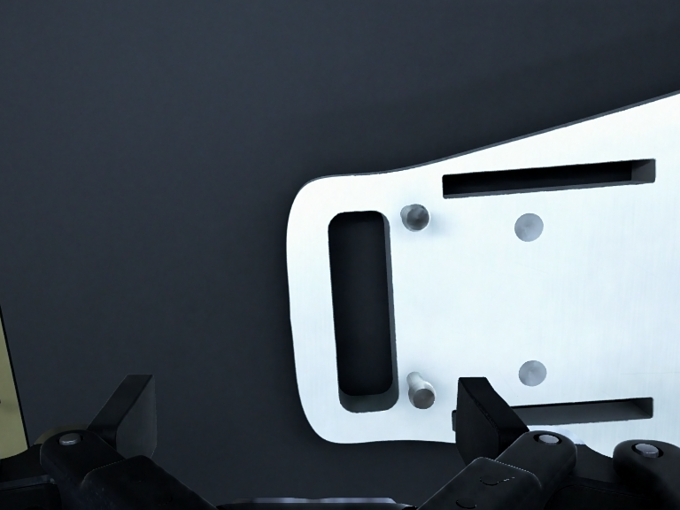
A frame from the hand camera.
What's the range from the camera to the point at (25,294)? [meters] approx. 0.303 meters
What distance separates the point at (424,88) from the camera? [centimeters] approx. 29.6 centimeters
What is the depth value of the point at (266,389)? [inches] approx. 12.4 inches
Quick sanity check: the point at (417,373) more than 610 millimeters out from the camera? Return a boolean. false
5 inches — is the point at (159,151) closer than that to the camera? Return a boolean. false
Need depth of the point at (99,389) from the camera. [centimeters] approx. 31.2 centimeters
